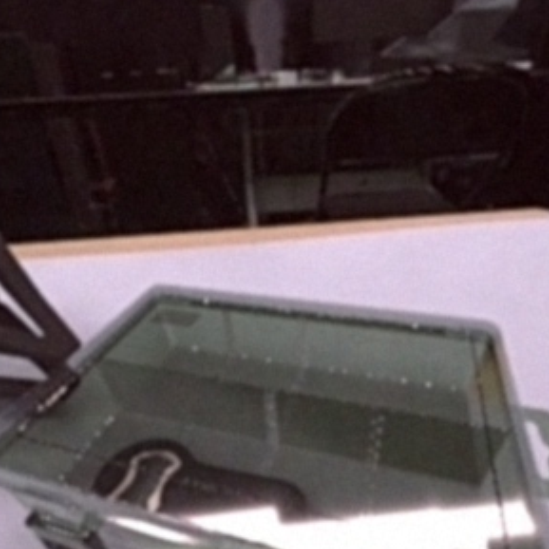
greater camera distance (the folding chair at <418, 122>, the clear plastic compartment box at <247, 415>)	The folding chair.
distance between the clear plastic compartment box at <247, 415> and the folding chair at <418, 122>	84.8 cm.
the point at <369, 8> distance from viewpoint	158.7 cm.
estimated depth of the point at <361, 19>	160.1 cm.
